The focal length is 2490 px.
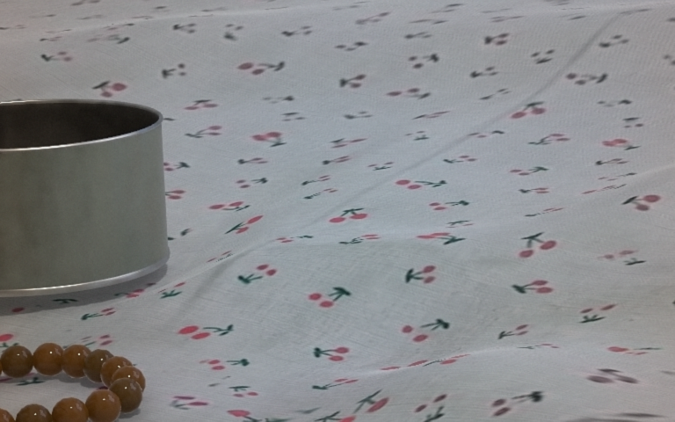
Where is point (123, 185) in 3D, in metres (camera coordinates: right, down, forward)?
(-0.074, -0.009, 0.863)

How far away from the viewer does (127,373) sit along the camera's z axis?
74.9cm

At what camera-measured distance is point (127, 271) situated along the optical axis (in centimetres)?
86.9

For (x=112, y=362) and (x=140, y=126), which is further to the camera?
(x=140, y=126)

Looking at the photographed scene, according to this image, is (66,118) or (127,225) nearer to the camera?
(127,225)

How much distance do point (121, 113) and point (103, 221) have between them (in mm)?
79

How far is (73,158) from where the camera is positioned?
2.785 feet

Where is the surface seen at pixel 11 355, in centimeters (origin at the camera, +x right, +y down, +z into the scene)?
(-10.2, 4.5, 78.0)

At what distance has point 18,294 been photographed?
853 mm

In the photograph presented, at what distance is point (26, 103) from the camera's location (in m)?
0.938

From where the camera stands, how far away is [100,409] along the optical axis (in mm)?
729

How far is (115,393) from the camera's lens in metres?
0.738

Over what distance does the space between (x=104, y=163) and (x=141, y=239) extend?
0.034 m

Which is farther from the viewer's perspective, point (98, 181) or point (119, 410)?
point (98, 181)

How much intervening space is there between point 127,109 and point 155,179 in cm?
5.4

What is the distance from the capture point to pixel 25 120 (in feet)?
3.083

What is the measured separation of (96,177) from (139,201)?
0.023m

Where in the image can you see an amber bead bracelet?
(98,364)
